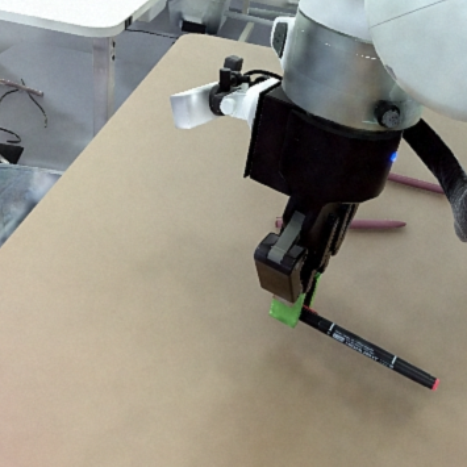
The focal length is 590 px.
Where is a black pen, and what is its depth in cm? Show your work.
Location: (359, 342)
Edges: (319, 323), (436, 385)
Size in the image = √((436 − 319)² + (385 − 323)²) = 132 px
Actual size ≈ 9.3 cm
Distance from the camera = focal length × actual size ÷ size in the image = 590 × 9.3 ÷ 132 = 41.6 cm
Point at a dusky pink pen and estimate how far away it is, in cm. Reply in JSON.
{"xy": [391, 225], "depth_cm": 61.7}
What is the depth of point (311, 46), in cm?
31.8
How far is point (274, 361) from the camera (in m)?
0.45
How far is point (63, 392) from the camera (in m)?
0.40
